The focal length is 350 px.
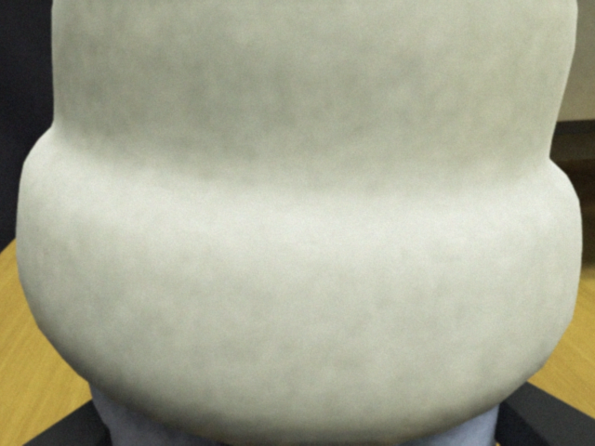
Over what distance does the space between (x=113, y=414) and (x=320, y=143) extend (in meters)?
0.06

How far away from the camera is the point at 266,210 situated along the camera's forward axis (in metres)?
0.04

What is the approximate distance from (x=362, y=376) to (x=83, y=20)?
0.169ft

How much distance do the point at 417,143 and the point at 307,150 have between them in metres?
0.01

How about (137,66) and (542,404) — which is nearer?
(137,66)

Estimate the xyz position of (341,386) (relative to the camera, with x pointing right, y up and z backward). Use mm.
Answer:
(4, -17, -35)

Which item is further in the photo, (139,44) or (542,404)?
(542,404)

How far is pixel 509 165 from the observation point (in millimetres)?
43

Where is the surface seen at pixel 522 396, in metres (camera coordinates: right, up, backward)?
(0.041, -0.032, -0.064)

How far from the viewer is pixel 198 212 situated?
1.46 inches

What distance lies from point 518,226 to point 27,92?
0.64 metres

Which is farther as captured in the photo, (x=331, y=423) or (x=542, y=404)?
(x=542, y=404)

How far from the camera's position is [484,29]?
0.04 metres

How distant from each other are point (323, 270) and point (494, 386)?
2.6 cm

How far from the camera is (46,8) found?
17.82 inches

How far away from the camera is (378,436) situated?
0.126ft

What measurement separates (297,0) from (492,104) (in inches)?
0.93

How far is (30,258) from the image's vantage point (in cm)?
4.7

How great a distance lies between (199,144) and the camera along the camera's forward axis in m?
0.04

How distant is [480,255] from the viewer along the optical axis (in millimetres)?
37

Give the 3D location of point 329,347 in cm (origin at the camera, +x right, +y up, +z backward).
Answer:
(0.3, -1.2, -3.5)
